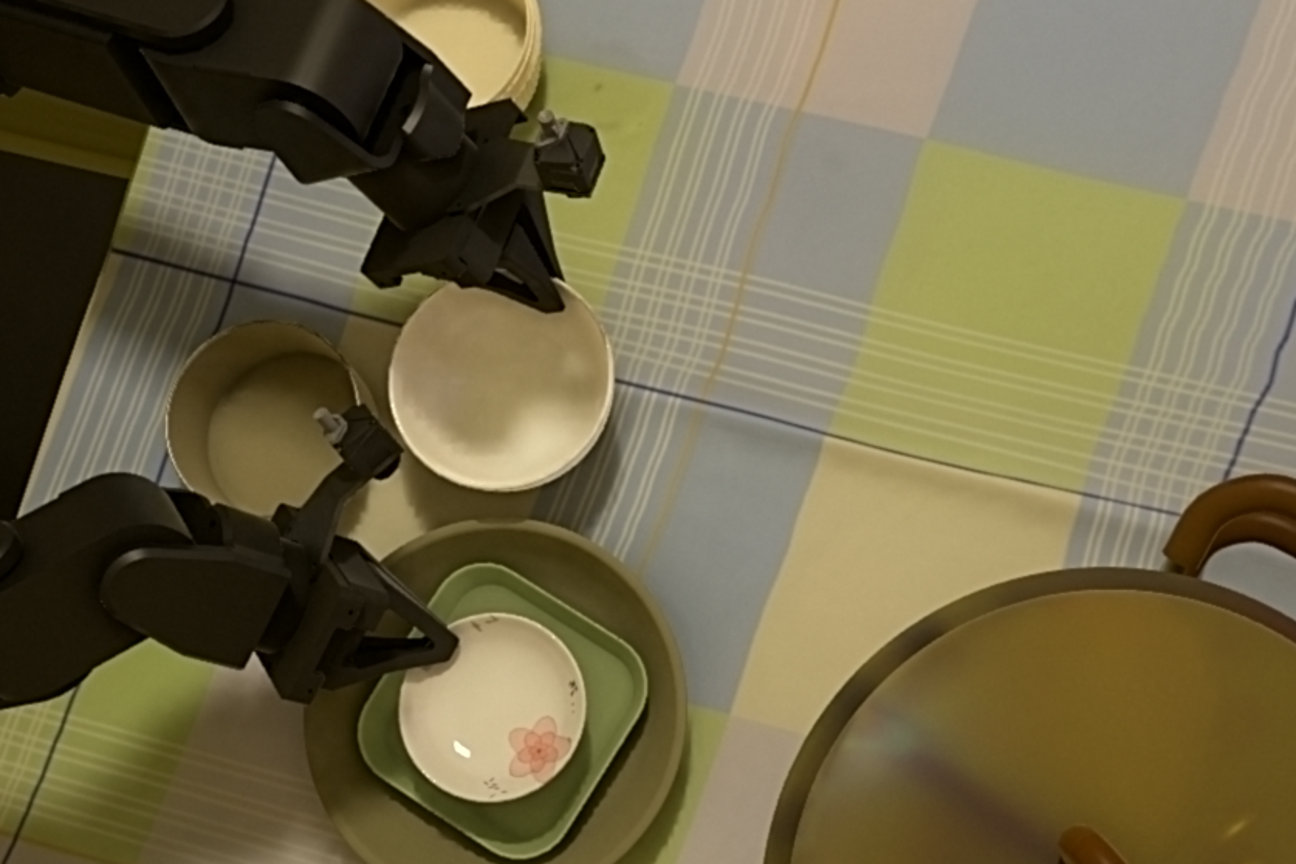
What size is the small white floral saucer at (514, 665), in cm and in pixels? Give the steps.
Physical span ≈ 10.0 cm
Edge pixels: (429, 779), (558, 639)
Span in pixels = √((558 - 429)² + (779 - 639)²) = 190 px
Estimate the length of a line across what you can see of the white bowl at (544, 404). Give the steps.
Physical span ≈ 12.1 cm
Edge pixels: (388, 390), (614, 380)
Span in pixels = √((614 - 388)² + (390 - 380)²) = 226 px
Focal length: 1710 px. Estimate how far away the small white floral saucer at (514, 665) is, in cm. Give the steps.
Distance from the camera = focal length × physical span / span in pixels = 1710 × 10.0 / 190 = 90.0 cm
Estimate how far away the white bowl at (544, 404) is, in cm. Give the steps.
Distance from the camera = focal length × physical span / span in pixels = 1710 × 12.1 / 226 = 91.6 cm
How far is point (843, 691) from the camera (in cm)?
70.8
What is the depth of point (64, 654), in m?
0.78
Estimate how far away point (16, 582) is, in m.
0.75
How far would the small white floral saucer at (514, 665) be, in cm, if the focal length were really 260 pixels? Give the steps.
Distance from the camera = focal length × physical span / span in pixels = 260 × 10.0 / 190 = 13.7 cm
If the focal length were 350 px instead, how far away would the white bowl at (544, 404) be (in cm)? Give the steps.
Distance from the camera = focal length × physical span / span in pixels = 350 × 12.1 / 226 = 18.7 cm
